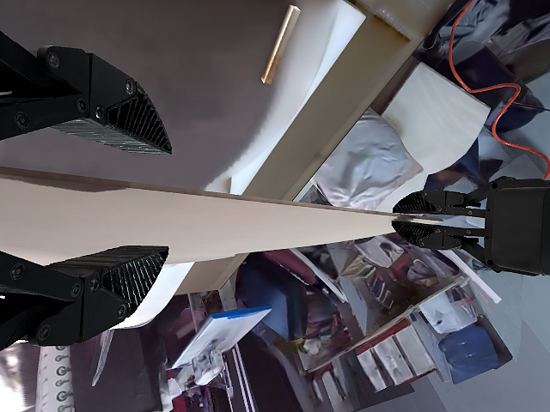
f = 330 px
Give the depth of the red air hose at (538, 153) relative to the camera.
34.2in

What is the depth value of the wooden batten at (277, 57)?
26.7in

From where this photo was taken, how far away is the spot at pixel (202, 113)?
29.3in

